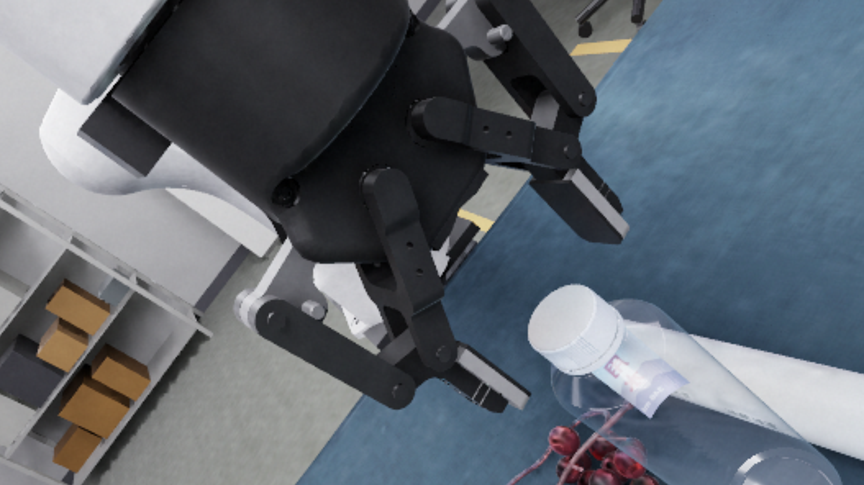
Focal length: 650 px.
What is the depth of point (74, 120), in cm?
55.1
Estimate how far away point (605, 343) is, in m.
0.24
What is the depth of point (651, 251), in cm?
49.2
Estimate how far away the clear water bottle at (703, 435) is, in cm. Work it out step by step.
Real span ≈ 5.2 cm
Edge pixels: (664, 479), (747, 387)
Apparent span = √((747 - 664)² + (479 - 387)²) = 124 px
Depth = focal length × real span / apparent span = 650 × 5.2 / 124 = 27.3 cm
